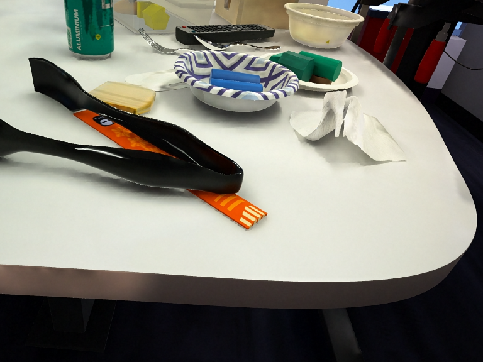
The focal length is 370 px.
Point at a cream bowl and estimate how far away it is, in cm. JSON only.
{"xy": [324, 27], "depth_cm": 67.8}
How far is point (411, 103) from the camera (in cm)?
52.2
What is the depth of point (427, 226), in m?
0.291
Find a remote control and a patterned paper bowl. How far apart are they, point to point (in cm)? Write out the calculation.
Remote control: at (217, 36), depth ~ 64.9 cm
Patterned paper bowl: at (197, 64), depth ~ 47.2 cm
Offset across the image ~ 11.2 cm
Depth offset = 64.9 - 47.2 = 17.7 cm
Distance = sqrt(offset across the image**2 + depth offset**2) = sqrt(11.2**2 + 17.7**2) = 20.9 cm
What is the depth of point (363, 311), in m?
1.138
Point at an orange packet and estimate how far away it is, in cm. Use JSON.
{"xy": [241, 210], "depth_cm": 27.2}
